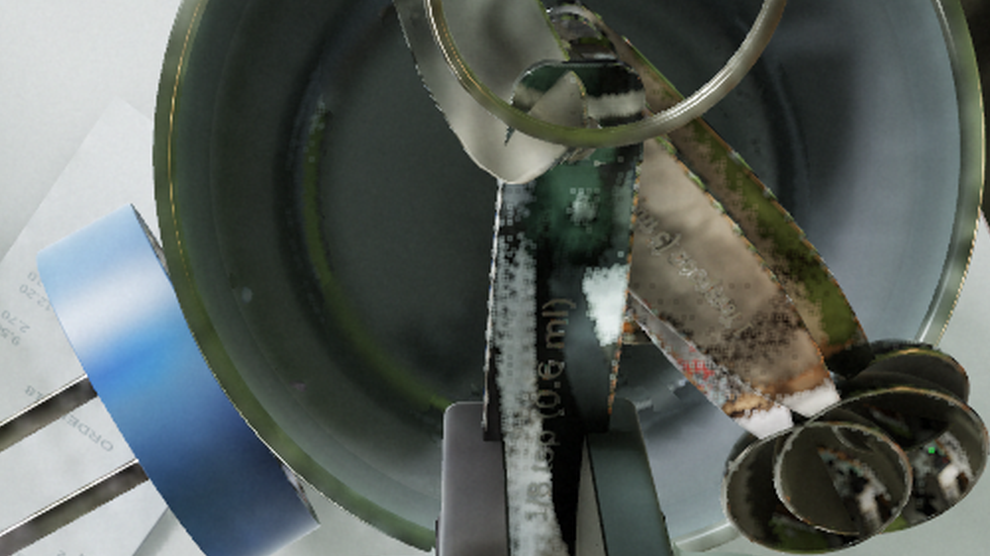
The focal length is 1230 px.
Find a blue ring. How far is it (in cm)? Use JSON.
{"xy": [173, 442], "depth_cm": 26.2}
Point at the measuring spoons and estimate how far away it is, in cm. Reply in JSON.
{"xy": [581, 244], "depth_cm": 11.8}
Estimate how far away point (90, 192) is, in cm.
35.9
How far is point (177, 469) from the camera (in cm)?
26.4
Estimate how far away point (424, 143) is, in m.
0.356
